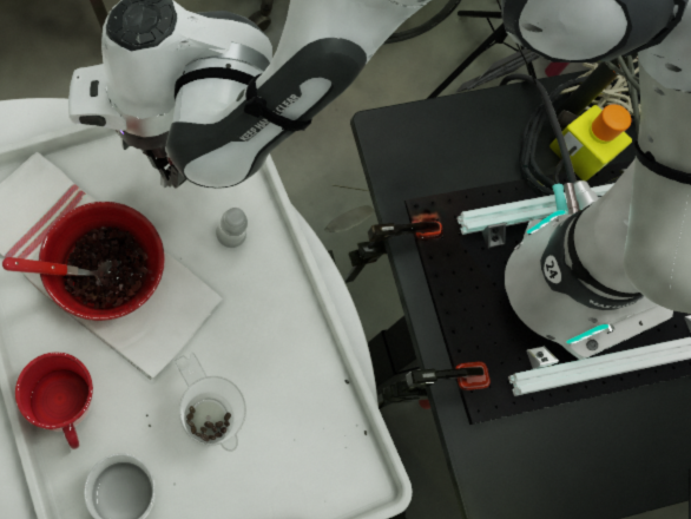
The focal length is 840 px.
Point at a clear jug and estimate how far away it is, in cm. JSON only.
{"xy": [212, 401], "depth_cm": 110.6}
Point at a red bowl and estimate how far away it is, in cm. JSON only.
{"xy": [60, 244], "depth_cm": 114.0}
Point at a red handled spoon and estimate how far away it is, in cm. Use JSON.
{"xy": [45, 268], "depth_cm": 108.6}
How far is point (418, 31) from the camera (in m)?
0.794
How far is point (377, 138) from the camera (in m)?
1.217
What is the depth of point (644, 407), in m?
1.101
